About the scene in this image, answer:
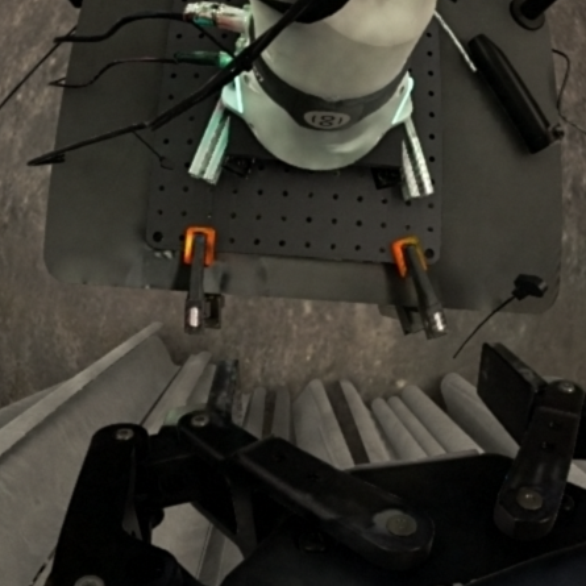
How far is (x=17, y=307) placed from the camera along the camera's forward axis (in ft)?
4.457

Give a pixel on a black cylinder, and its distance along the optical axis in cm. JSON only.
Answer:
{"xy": [530, 131], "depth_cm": 45.3}

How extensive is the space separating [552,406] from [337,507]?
0.227ft

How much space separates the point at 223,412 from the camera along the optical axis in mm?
119

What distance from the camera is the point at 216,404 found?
4.79 inches

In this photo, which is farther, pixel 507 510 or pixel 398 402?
pixel 398 402

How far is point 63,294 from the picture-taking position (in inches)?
53.66

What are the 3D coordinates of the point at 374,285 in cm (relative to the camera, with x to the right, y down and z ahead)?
(8.6, -0.8, 48.6)

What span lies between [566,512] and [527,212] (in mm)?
489

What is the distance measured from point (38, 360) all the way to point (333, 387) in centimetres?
96.0

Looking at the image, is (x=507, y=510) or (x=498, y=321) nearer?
(x=507, y=510)

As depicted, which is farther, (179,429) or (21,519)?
(21,519)

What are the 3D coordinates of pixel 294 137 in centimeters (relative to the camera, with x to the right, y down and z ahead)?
(0.2, -13.1, 37.8)

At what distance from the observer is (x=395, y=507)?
0.073 metres

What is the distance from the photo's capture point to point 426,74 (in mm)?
463

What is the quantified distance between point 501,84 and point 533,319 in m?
1.158

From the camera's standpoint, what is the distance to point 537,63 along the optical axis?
0.483 metres

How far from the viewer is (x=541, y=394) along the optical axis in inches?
4.83
